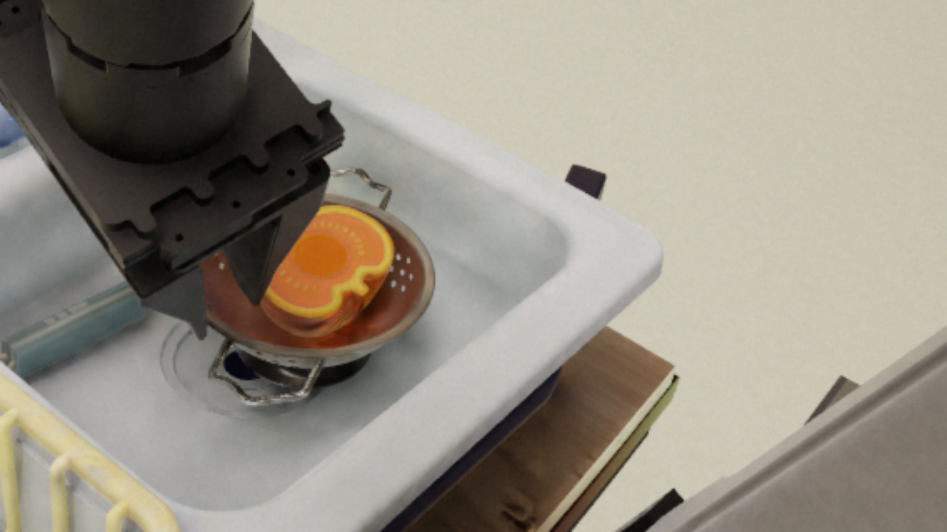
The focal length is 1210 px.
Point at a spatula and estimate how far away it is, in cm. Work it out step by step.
Pixel: (119, 307)
Endpoints: (59, 312), (79, 351)
Apparent span = √((79 - 59)² + (351 - 312)²) = 44 px
Physical span ≈ 1.7 cm
Distance from the camera = focal length · physical span / apparent span = 1210 · 1.7 / 44 = 46.8 cm
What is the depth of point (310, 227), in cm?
49.5
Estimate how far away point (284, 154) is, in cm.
37.5
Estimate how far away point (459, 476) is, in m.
0.466
